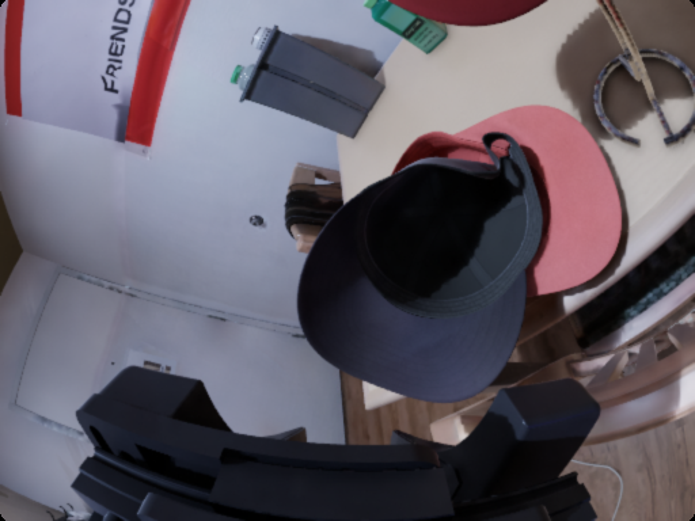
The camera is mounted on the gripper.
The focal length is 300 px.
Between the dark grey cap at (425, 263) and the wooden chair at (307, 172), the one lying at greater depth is the wooden chair.
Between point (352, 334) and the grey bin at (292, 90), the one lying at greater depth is the grey bin at (292, 90).
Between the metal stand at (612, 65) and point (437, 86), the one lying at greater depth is point (437, 86).
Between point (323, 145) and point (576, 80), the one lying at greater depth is point (323, 145).
